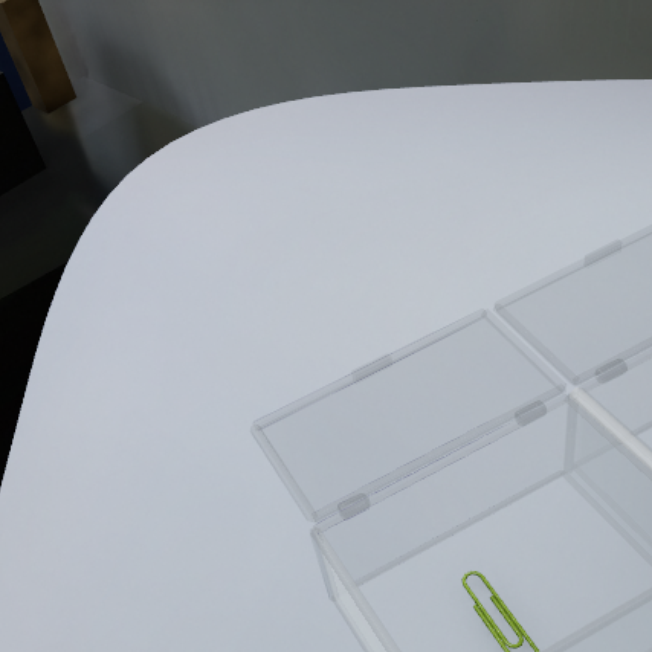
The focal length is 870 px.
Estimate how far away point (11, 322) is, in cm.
97.9
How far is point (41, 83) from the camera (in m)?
1.208
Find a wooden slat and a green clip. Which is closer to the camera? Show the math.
Wooden slat: pixel (40, 60), depth ≈ 119.1 cm
Green clip: pixel (509, 614), depth ≈ 22.7 cm
Depths: 22.7 < 119.1
Closer: green clip
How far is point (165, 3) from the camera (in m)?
0.996
